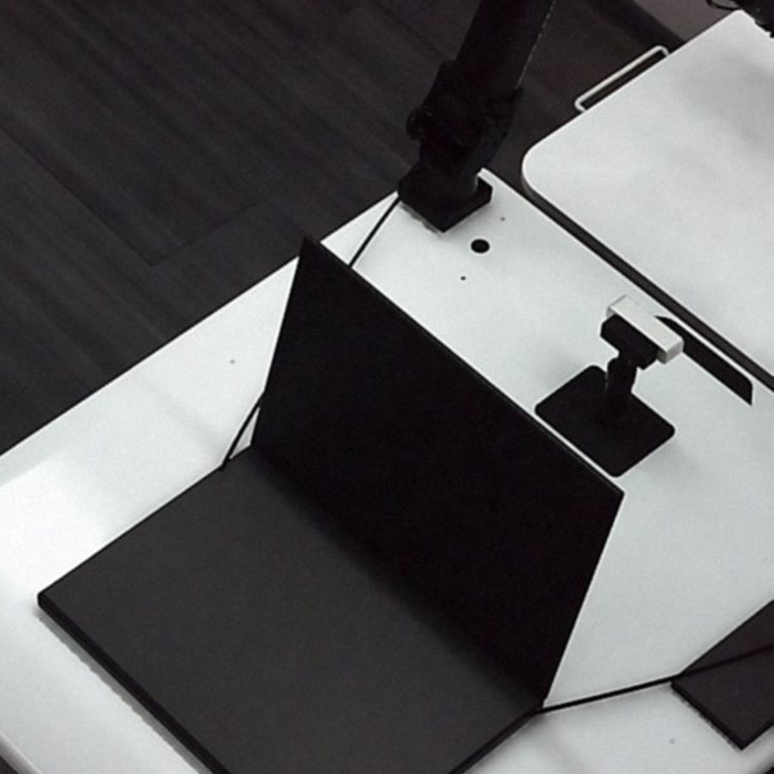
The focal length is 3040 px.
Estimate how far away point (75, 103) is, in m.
4.15
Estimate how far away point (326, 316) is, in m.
2.65
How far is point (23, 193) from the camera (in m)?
4.05
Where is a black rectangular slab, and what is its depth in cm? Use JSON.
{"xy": [274, 598], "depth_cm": 269.1}
